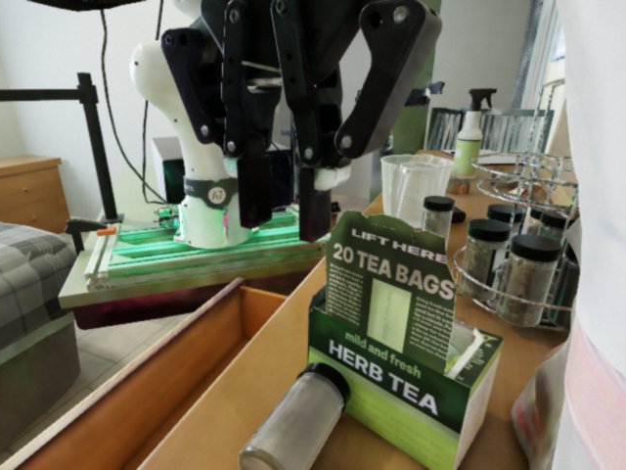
- Given the silver wire spice rack seen at column 572, row 209 and the spice jar seen at column 289, row 449, return the one farther from the camera.
(a) the spice jar
(b) the silver wire spice rack
- b
- Could you estimate how far the point at column 531, row 120 is from the camera?
(a) 906 millimeters
(b) 3311 millimeters
(c) 1732 millimeters
(d) 474 millimeters
- c
- Which one is more in the foreground, the point at column 555, row 174 or the tea box seen at column 376, row 291?
(a) the point at column 555, row 174
(b) the tea box seen at column 376, row 291
- b
- From where this photo was taken, how far away is the point at column 618, row 350?
(a) 79 millimeters
(b) 164 millimeters
(c) 114 millimeters
(d) 235 millimeters
- a
- Depth reading at the point at column 276, row 235?
(a) 861 millimeters
(b) 1759 millimeters
(c) 421 millimeters
- a
- Depth of the point at column 250, row 292 from the viewer?
(a) 161 millimeters
(b) 736 millimeters
(c) 443 millimeters
(d) 267 millimeters
- b
